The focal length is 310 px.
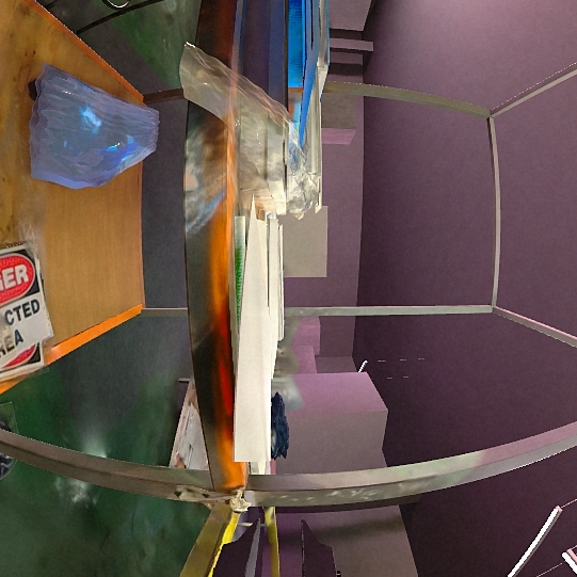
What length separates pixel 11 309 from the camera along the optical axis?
52.4cm

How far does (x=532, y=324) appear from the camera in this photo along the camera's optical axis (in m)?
0.973

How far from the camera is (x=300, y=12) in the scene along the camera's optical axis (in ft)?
0.583

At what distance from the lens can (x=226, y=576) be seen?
0.258ft

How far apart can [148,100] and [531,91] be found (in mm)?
1633

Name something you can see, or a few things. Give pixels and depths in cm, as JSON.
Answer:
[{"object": "danger sign", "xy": [23, 365], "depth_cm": 55.5}, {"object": "white board", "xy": [245, 351], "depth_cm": 25.9}]

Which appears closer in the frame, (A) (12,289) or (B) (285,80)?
(B) (285,80)

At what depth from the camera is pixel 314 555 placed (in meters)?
0.093

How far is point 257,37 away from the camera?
0.285 meters

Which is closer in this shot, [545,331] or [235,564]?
[235,564]

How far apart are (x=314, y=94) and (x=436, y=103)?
0.973 m

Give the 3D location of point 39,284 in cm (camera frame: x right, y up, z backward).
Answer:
(-64.7, 2.0, -63.3)

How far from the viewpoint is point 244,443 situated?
229mm

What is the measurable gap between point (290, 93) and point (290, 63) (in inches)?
0.95

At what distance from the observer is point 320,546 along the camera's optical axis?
99mm

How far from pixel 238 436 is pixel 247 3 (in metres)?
0.470

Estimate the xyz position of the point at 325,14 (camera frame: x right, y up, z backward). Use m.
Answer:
(0.079, 0.629, -0.517)
